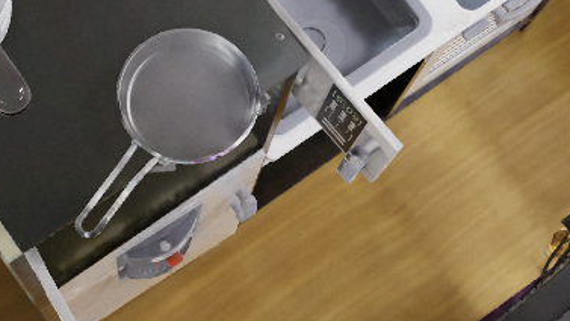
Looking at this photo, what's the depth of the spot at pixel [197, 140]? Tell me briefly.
Roughly 114.6 centimetres.
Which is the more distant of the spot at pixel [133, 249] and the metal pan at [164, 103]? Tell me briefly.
The spot at pixel [133, 249], I'd say.
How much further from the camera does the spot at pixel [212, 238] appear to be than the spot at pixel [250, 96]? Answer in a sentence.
It's 69.7 centimetres deeper.
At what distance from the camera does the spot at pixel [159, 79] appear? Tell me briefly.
Roughly 115.5 centimetres.
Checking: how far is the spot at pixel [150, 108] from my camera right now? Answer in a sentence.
It's roughly 114.9 centimetres from the lens.
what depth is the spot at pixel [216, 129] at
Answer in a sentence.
The spot at pixel [216, 129] sits about 115.0 centimetres away.
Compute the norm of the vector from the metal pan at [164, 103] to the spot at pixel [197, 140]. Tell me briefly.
~4.3 centimetres
